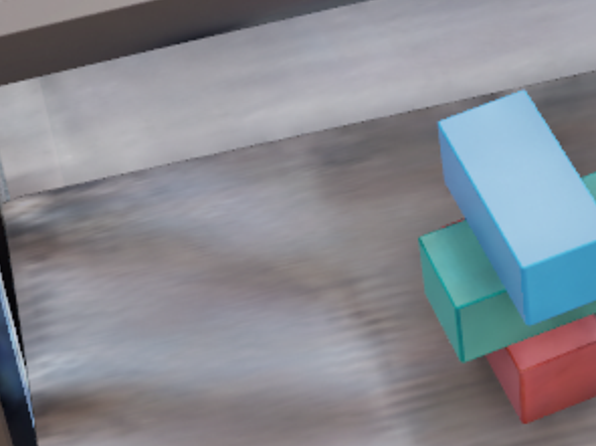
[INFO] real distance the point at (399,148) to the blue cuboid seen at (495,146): 0.12 m.
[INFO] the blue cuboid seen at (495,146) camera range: 0.61 m.
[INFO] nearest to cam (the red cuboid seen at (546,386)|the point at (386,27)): The red cuboid seen at (546,386).
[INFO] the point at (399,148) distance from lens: 0.73 m.
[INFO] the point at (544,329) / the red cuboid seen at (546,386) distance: 0.02 m.
